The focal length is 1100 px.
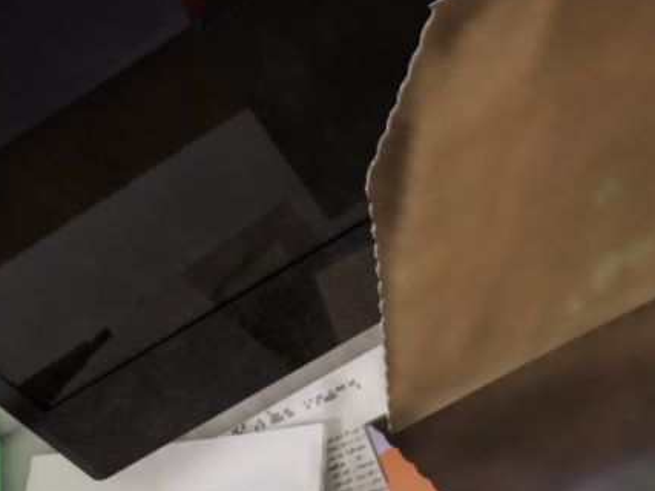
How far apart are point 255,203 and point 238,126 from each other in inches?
1.43

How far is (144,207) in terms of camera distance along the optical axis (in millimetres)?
398

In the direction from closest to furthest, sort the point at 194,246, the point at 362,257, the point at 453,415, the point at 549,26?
the point at 549,26, the point at 453,415, the point at 194,246, the point at 362,257

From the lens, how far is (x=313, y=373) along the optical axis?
0.519 m

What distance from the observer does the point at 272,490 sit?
474 millimetres

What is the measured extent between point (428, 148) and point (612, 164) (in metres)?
0.050

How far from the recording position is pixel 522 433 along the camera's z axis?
13.70 inches

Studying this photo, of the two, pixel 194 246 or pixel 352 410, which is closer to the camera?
pixel 194 246

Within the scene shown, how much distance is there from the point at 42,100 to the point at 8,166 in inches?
1.11

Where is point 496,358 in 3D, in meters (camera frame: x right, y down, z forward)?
(0.047, 0.031, 0.307)

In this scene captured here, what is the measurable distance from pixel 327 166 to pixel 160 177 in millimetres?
63

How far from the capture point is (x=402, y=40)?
0.385 metres

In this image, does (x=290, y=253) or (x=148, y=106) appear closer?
(x=148, y=106)

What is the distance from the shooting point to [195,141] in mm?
386

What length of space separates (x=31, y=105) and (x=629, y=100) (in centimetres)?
19.8

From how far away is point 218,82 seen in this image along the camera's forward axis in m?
0.373

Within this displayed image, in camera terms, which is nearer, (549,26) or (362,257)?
(549,26)

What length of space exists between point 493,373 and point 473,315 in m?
0.030

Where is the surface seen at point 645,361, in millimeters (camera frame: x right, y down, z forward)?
(96, 35, 337)

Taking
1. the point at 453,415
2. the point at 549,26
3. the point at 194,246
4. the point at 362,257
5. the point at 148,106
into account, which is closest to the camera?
the point at 549,26

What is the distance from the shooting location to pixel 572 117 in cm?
24.6

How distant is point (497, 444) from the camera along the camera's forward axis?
349 millimetres

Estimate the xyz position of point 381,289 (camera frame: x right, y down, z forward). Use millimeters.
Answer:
(13, 11, 270)
